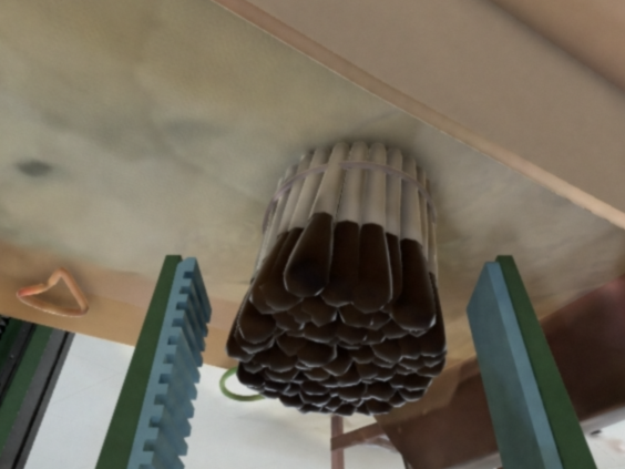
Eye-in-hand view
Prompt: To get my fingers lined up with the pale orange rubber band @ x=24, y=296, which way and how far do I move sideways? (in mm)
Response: left 117 mm

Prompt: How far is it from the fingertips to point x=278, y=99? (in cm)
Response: 5.0 cm

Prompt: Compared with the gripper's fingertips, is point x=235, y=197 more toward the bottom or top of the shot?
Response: top

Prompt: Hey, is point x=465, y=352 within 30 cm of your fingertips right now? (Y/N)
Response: Y

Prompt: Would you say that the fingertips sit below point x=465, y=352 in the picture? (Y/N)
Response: N

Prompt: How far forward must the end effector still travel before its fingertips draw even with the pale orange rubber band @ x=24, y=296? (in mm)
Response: 32 mm

